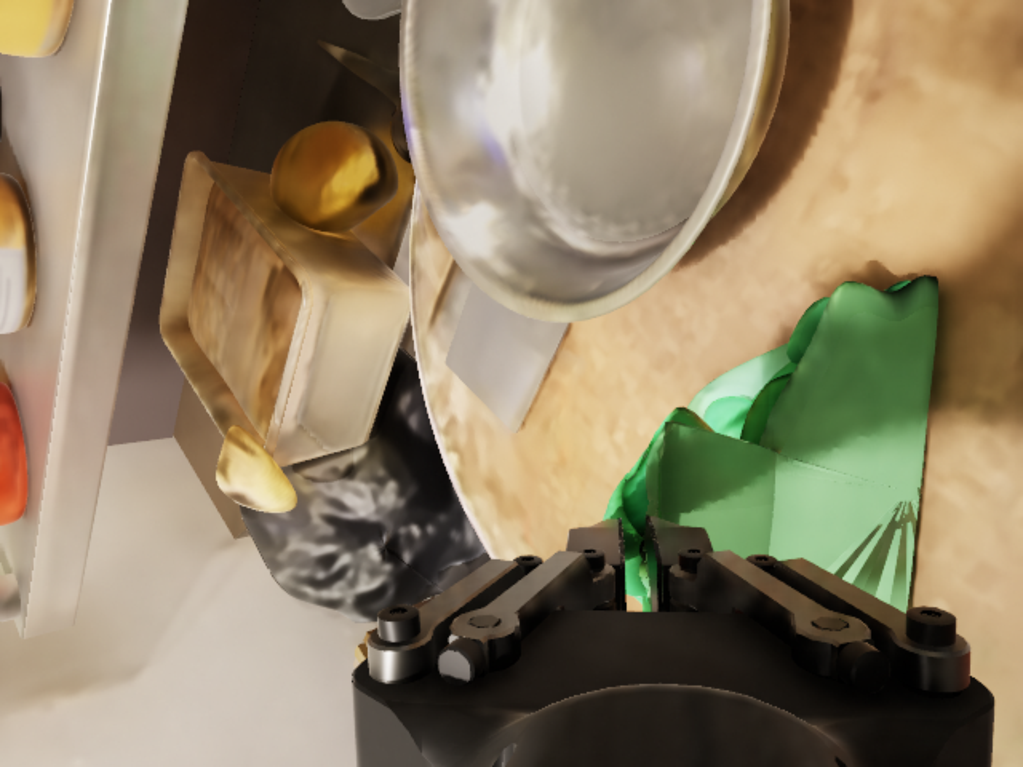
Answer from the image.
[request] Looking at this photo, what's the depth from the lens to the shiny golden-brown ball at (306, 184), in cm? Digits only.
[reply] 56.3
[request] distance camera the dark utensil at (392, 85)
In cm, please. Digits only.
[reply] 56.6
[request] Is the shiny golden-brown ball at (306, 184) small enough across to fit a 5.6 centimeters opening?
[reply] no
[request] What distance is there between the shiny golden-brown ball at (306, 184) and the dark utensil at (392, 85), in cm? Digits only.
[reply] 9.2
